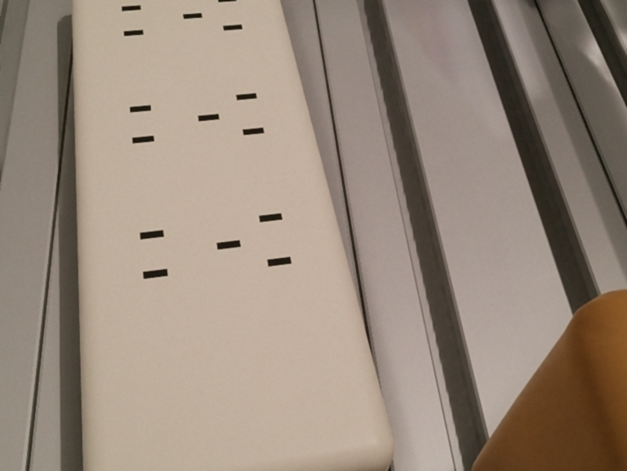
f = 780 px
Input: Which of these two is further from the camera: the point at x=137, y=393, the point at x=444, y=126?
Output: the point at x=444, y=126
Input: Which of these two is further from the camera: the point at x=212, y=163, the point at x=489, y=124?
Output: the point at x=489, y=124
Input: Which of these two is further from the camera: the point at x=592, y=414, the point at x=464, y=7?
Output: the point at x=464, y=7
Input: Along the viewing direction, how far away is the point at x=2, y=88?
Output: 11.1 inches
Input: Any idea how far the point at x=137, y=393 is from the point at x=592, y=414?
Output: 3.9 inches
Input: For the log: distance between the point at x=444, y=126 and the point at x=2, y=88?
Output: 6.3 inches
Input: Kindly provide the distance between the point at x=464, y=7 and the point at x=489, y=124.
Output: 2.5 inches
